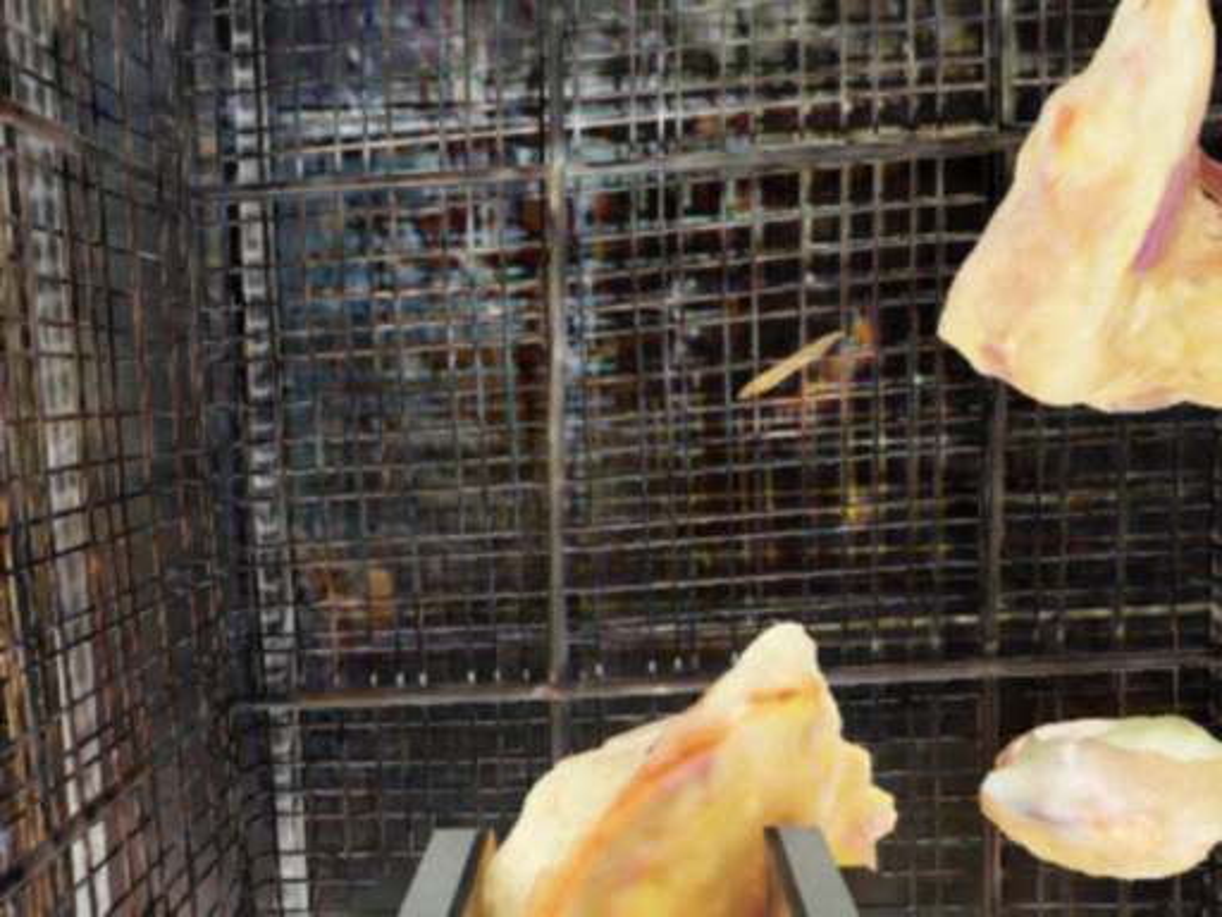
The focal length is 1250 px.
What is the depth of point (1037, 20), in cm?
28.0
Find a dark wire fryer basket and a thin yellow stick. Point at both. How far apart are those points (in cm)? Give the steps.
Dark wire fryer basket: at (187, 192), depth: about 26.0 cm
Thin yellow stick: at (822, 349), depth: about 26.9 cm
Gap in the image plane: about 13.7 cm
Depth gap = 26.9 - 26.0 = 0.9 cm
Straight-line distance = sqrt(gap in the image plane^2 + depth gap^2) = sqrt(13.7^2 + 0.9^2) = 13.7 cm
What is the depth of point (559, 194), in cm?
26.6
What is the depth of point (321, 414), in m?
0.288
